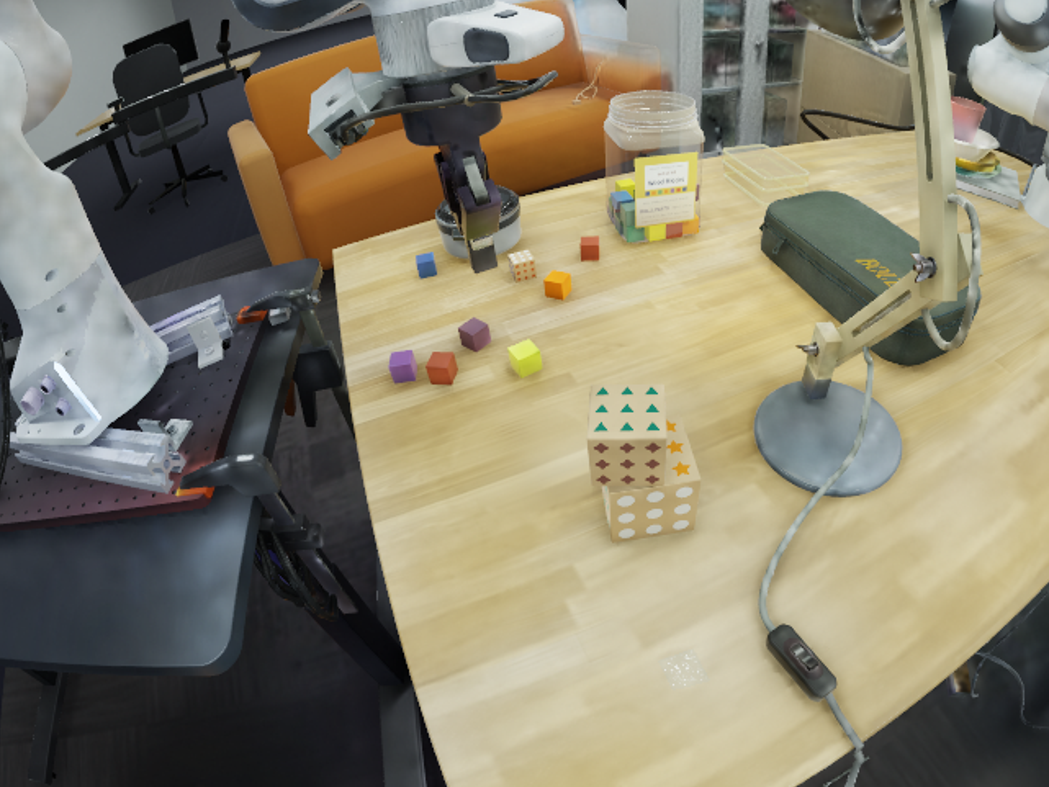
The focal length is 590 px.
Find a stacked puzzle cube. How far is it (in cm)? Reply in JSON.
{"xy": [637, 444], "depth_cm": 39.2}
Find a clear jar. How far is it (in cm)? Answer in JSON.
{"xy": [637, 162], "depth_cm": 74.1}
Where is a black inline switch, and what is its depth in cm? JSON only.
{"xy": [812, 671], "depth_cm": 35.2}
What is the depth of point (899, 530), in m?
0.454
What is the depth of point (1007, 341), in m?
0.639
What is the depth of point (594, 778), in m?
0.322
